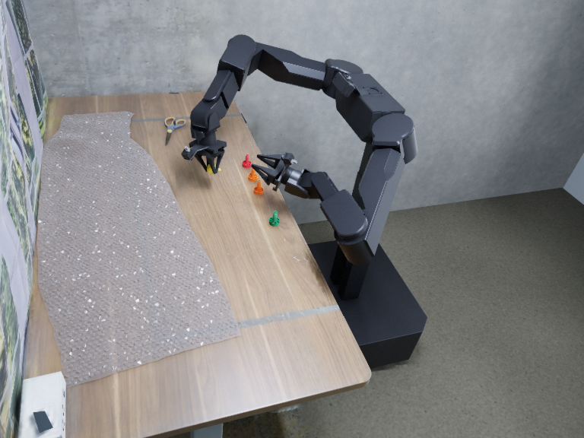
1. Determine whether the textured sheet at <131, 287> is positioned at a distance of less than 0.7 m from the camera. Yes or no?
No.
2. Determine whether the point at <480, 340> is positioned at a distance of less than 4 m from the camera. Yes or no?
Yes.
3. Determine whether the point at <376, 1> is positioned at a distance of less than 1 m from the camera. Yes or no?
No.
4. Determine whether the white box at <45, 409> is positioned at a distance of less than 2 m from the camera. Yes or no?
Yes.
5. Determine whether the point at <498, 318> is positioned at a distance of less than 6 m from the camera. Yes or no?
Yes.
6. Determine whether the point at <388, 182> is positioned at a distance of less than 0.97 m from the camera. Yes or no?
No.
